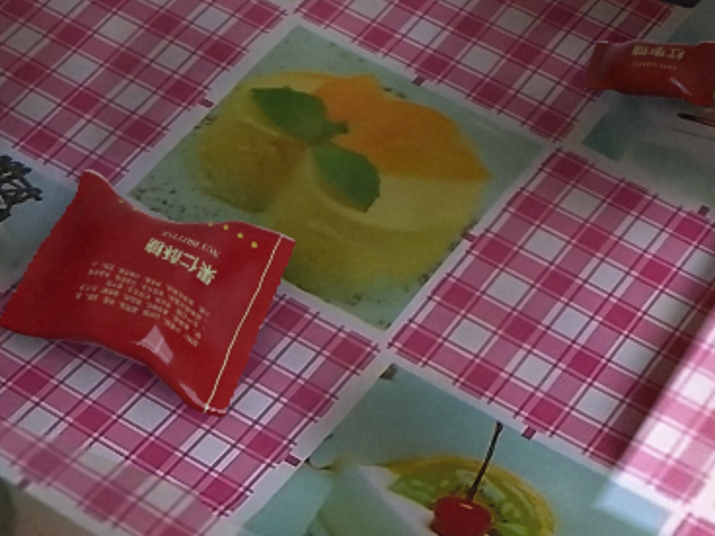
Report the depth value at the small red candy pack at column 655, row 78.
A. 2.088 metres B. 0.272 metres C. 1.059 metres D. 0.537 metres
=> C. 1.059 metres
I want to know how far the surface at column 63, row 482 is from the camera.
A. 0.919 metres B. 2.549 metres C. 4.244 metres D. 1.530 metres
=> A. 0.919 metres
The red snack pack at column 189, row 316 to the surface at column 201, row 131, how far?
A. 0.116 metres B. 0.058 metres
=> A. 0.116 metres
How far back from the lens is the red snack pack at column 189, row 316?
A. 0.952 metres B. 2.019 metres
=> A. 0.952 metres
What's the camera's distance to the surface at column 228, row 149?
A. 0.492 metres B. 1.039 metres
=> B. 1.039 metres
Estimate the camera's range to the surface at column 242, row 390.
A. 1.766 metres B. 0.283 metres C. 0.959 metres D. 0.521 metres
=> C. 0.959 metres
How far apart are the small red candy pack at column 655, row 78 and the surface at column 602, row 476 in real space, point to point?
A. 0.393 metres B. 0.090 metres C. 0.188 metres D. 0.043 metres
=> C. 0.188 metres
What's the depth to the surface at column 602, row 476?
A. 0.592 metres B. 0.945 metres
=> B. 0.945 metres
